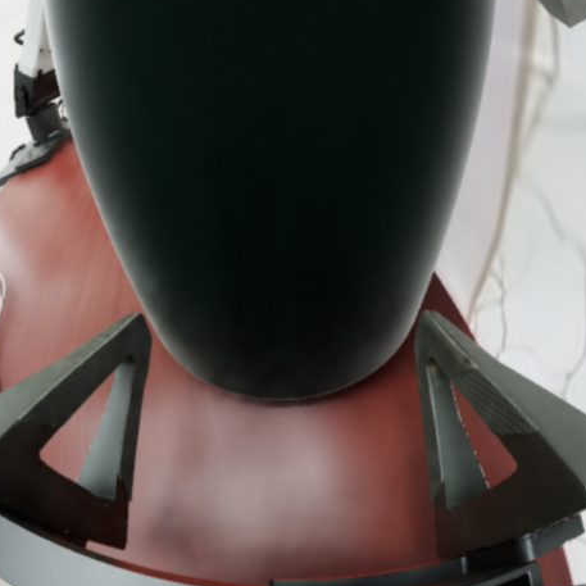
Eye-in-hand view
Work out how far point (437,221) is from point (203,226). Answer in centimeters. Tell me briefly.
The actual distance between point (437,221) and point (203,226) is close to 6.8 centimeters.
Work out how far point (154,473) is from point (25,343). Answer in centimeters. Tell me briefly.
The actual distance between point (154,473) and point (25,343) is close to 13.7 centimeters.
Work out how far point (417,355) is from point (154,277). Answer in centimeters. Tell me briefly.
The actual distance between point (417,355) and point (154,277) is close to 8.9 centimeters.
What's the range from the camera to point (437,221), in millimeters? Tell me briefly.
The camera sees point (437,221) at a depth of 89 millimeters.
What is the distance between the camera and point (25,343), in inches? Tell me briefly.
The camera is separated from point (25,343) by 6.4 inches.
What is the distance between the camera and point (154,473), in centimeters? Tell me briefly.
The z-distance from the camera to point (154,473) is 12.1 centimeters.
